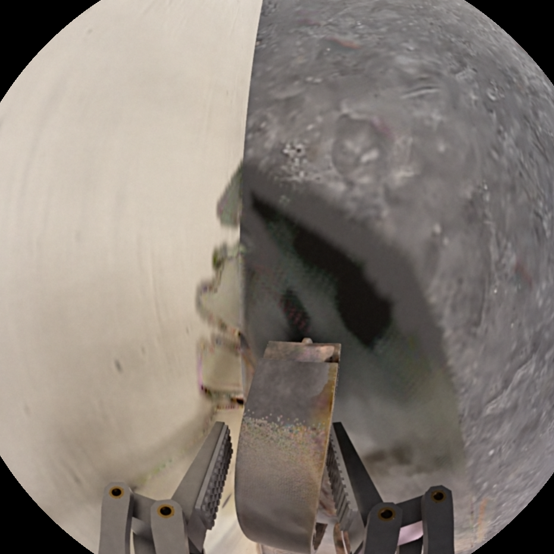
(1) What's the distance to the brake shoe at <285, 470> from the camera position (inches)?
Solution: 2.8
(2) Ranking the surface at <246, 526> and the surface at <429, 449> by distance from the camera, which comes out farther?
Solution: surface at <429, 449>
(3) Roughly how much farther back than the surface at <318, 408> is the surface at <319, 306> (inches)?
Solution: 1.9
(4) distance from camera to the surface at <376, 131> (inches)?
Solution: 4.4
